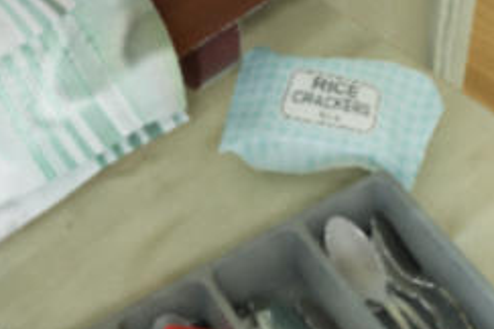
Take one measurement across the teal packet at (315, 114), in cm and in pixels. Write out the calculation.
Real size ≈ 13.6 cm
Endpoints: (232, 102), (432, 131)
Apparent size = √((432 − 232)² + (131 − 102)²) = 202 px
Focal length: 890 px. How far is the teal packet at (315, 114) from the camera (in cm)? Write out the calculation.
Depth = focal length × real size / apparent size = 890 × 13.6 / 202 = 59.9 cm
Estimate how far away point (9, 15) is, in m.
0.492
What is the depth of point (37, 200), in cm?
48.1
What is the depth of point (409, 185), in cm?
57.2
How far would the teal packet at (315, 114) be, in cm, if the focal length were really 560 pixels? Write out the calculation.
Depth = focal length × real size / apparent size = 560 × 13.6 / 202 = 37.7 cm
